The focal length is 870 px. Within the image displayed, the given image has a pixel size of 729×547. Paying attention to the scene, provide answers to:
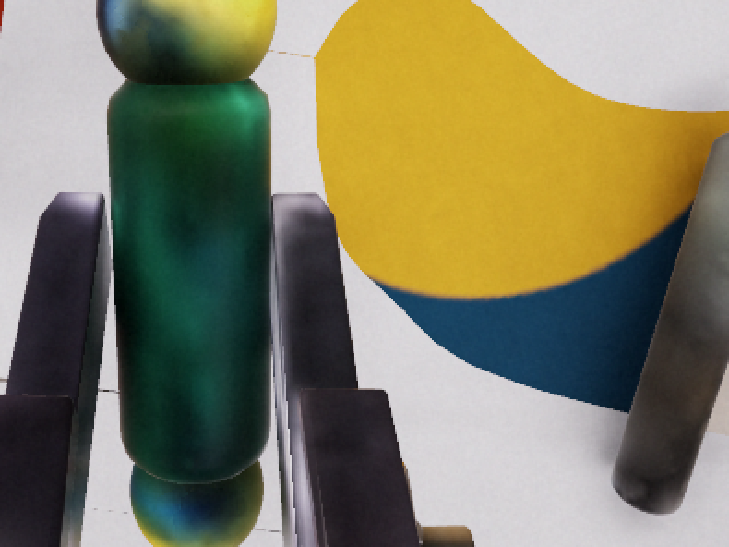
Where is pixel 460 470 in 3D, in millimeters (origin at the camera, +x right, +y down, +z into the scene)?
(22, 47, 228)

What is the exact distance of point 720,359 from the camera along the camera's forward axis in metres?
0.210

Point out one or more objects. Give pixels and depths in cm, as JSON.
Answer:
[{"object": "dark bar", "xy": [704, 328], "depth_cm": 20.8}, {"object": "toy", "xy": [200, 350], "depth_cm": 12.4}]

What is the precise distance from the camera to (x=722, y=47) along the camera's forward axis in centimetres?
20.6

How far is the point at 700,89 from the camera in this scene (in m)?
0.209

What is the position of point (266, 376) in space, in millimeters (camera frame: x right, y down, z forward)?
(-16, 15, 135)

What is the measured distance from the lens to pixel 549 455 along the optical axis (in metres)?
0.232

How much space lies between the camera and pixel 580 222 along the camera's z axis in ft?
0.707

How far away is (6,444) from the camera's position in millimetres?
94

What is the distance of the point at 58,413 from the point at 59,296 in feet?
0.067

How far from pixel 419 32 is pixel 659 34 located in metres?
0.053

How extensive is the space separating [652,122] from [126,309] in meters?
0.137

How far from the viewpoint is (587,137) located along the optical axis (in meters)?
0.209

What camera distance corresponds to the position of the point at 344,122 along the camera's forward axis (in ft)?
0.647
